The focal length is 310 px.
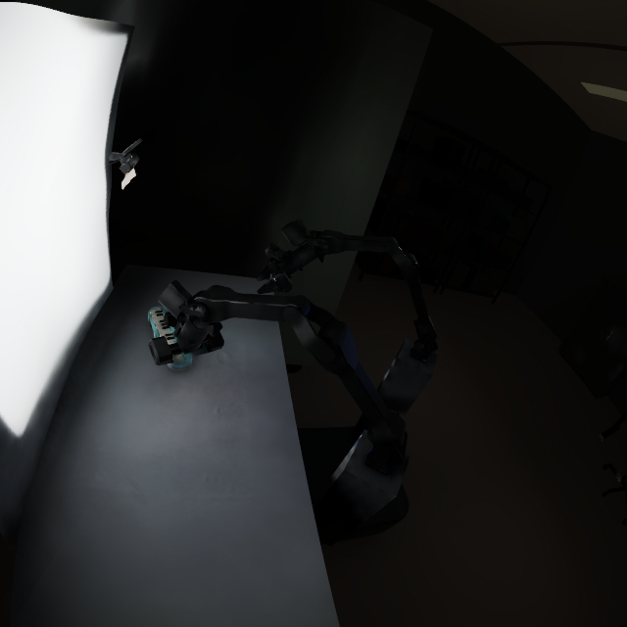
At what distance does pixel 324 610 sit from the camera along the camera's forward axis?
37.7cm

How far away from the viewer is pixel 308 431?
1302 mm

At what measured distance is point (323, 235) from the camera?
2.836ft

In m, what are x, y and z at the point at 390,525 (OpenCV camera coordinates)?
(0.315, 0.867, 1.055)

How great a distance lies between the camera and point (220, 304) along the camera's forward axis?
57.0cm

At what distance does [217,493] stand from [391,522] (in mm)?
854

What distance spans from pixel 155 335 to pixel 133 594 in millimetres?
635

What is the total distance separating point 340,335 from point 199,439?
1.264ft

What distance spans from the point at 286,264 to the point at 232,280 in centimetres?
35.1

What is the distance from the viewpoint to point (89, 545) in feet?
1.136

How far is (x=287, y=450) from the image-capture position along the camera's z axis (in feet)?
2.157

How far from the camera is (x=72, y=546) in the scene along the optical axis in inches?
12.90

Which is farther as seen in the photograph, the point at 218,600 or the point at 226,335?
the point at 226,335

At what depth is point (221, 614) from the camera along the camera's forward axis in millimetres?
333

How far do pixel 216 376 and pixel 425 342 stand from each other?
0.669 m

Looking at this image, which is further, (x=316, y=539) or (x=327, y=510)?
(x=327, y=510)

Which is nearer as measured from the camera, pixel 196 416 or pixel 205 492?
pixel 205 492

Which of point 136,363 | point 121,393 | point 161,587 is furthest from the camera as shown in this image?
point 136,363

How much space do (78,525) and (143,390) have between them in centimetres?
36.4

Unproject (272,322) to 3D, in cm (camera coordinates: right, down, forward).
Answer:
(-13.3, 3.1, 102.3)

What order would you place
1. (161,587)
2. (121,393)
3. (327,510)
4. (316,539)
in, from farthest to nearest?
(327,510)
(121,393)
(316,539)
(161,587)

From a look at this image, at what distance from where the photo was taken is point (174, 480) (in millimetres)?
520

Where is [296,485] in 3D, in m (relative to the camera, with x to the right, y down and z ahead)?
(-0.036, 0.360, 0.590)
